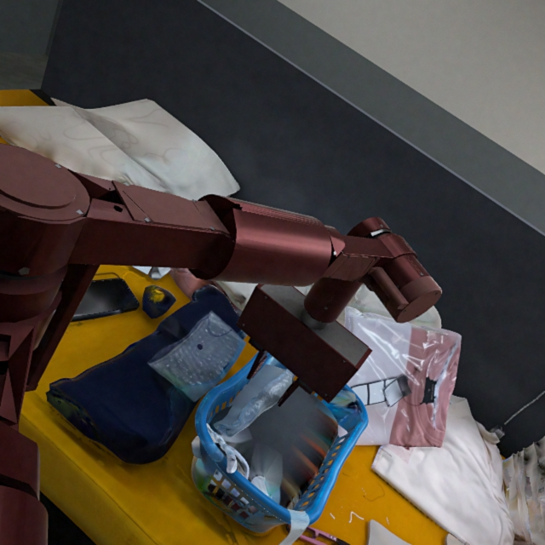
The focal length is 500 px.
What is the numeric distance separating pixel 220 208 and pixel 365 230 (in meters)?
0.215

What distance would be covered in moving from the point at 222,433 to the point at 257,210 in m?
0.430

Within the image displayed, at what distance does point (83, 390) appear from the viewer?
0.645 m

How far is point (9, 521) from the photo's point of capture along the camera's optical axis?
0.175 meters

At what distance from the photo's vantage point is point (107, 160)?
1.070 m

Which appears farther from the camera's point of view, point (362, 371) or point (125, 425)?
point (362, 371)

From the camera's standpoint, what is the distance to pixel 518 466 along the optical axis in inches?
40.03

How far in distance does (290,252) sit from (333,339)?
272 millimetres

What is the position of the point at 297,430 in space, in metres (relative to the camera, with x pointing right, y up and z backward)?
(0.039, -0.244, -0.776)

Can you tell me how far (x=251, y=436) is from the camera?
72.3 cm

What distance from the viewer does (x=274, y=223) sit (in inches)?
14.01

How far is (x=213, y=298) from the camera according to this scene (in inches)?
35.51

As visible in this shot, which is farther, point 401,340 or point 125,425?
point 401,340

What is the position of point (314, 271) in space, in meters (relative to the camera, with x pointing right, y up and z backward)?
(0.033, 0.001, -0.393)

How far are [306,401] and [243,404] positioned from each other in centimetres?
13.2

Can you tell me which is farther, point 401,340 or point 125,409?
point 401,340

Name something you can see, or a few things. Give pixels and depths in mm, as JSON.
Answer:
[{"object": "blue plastic basket", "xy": [265, 519], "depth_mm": 635}, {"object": "navy garment", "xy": [101, 401], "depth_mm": 640}]

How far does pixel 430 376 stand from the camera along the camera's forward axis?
0.955m
